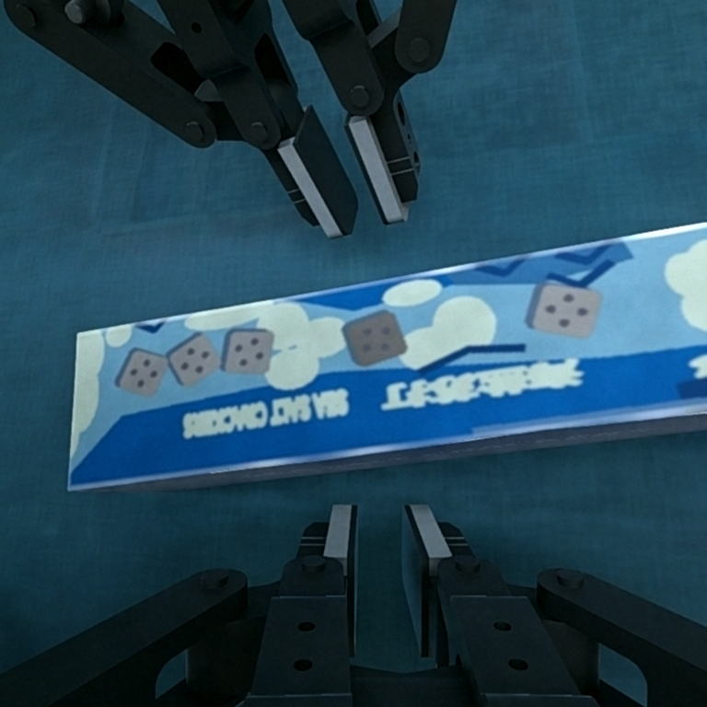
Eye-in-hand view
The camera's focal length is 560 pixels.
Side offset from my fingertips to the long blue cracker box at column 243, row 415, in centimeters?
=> 4 cm left
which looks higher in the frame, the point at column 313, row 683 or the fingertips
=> the fingertips
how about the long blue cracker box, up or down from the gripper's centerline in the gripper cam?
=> up
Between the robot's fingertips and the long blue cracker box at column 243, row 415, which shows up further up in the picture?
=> the long blue cracker box at column 243, row 415
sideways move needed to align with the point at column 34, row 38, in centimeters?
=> 9 cm left
